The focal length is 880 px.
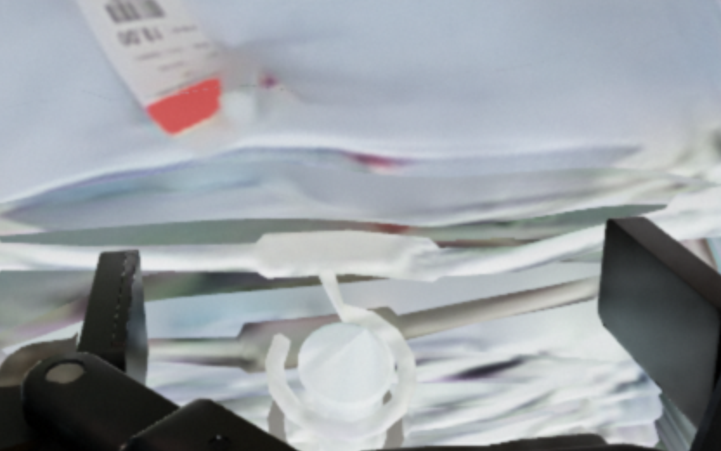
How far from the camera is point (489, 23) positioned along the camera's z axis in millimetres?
315

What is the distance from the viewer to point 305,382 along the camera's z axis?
0.234m

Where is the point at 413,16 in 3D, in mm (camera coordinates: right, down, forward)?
(19, -77, 324)

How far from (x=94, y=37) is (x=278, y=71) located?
2.60 inches

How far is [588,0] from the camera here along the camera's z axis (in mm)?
316

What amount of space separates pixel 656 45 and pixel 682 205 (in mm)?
56

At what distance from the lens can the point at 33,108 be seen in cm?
28.4

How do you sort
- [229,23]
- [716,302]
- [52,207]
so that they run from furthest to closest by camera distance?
[229,23] → [52,207] → [716,302]

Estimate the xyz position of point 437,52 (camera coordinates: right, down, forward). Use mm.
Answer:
(27, -61, 314)

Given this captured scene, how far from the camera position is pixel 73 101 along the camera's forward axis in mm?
285

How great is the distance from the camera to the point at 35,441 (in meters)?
0.107

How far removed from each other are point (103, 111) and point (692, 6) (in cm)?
20.7

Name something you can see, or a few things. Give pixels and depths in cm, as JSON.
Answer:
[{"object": "lavender garment", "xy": [385, 98], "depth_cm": 30.7}, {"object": "white clothes rack", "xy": [352, 382], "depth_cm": 23.5}]

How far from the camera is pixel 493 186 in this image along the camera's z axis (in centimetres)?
32.0

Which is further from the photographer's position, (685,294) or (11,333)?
(11,333)

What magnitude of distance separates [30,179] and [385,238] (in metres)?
0.116

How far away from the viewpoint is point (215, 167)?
0.310 m

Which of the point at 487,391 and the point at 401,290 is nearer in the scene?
the point at 401,290
